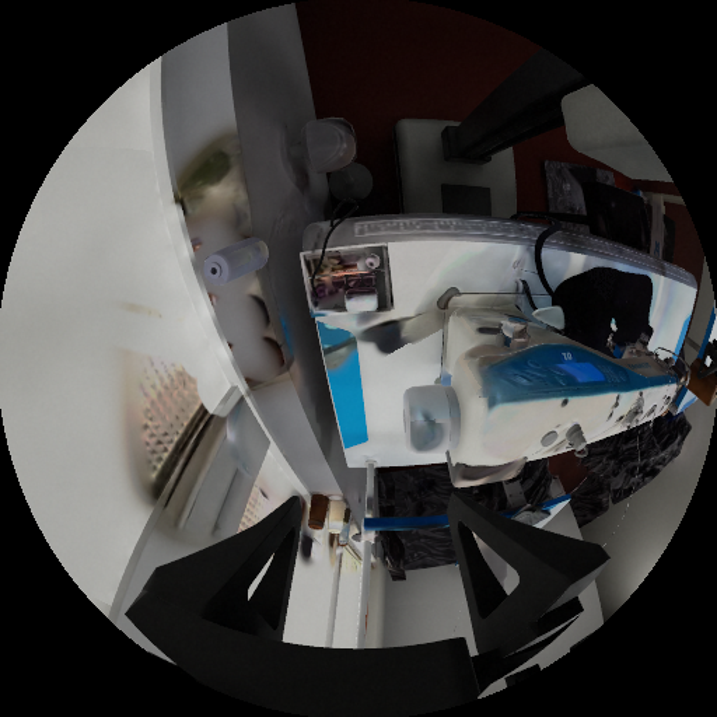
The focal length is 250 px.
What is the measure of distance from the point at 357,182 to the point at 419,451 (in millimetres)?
1044

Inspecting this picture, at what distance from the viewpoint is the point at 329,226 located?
32.1cm

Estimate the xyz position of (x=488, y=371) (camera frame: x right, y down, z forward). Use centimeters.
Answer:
(12.1, 1.2, 21.2)

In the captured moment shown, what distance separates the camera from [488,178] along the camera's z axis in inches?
26.60

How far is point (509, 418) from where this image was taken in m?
0.20

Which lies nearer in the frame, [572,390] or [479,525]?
[479,525]

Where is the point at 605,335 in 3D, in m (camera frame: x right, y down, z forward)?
(0.541, -0.051, 0.351)

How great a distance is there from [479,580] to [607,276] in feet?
1.80

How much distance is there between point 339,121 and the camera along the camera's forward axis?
1.112 feet

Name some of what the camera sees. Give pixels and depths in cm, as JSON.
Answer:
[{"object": "handwheel", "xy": [427, 404], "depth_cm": 23.4}, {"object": "black cord", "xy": [538, 241], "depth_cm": 27.9}, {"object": "lilac thread spool", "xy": [235, 265], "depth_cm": 25.3}]

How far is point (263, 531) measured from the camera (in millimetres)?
63

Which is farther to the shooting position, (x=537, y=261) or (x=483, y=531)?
(x=537, y=261)

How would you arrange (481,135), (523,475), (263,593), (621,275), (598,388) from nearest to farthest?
(263,593), (598,388), (621,275), (481,135), (523,475)

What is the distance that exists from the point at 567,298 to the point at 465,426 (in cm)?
34.6

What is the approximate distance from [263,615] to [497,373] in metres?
0.24

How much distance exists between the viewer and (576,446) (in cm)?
18.0

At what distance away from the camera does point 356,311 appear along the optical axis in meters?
0.37

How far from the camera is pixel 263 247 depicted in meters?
0.32
